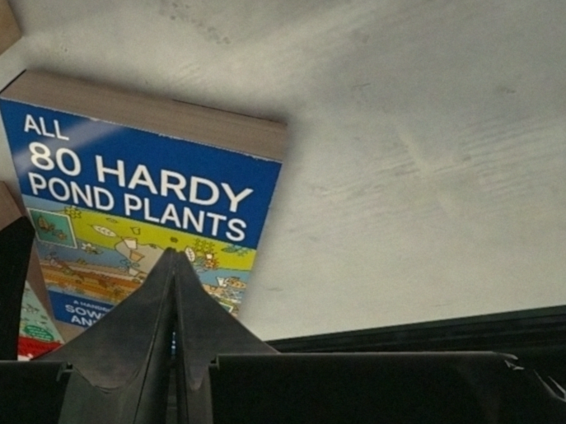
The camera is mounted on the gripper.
What distance is the spot at (387, 356) from the camera at?
Options: 4.0 cm | 6.2 cm | 2.6 cm | 9.8 cm

2.6 cm

The spot at (84, 280) or the spot at (451, 38), which one's closer?
Options: the spot at (451, 38) | the spot at (84, 280)

the spot at (451, 38)

From where the camera is, is the spot at (87, 12) the more distant one compared to the spot at (422, 256)?
Options: No | Yes

No

Measure the spot at (387, 356) to the spot at (451, 38), straight line.
Options: 7.9 cm | 17.1 cm

17.1 cm

dist the spot at (322, 316) to the spot at (87, 12)?
Options: 59.9 cm | 15.2 cm | 37.9 cm | 24.0 cm

24.0 cm

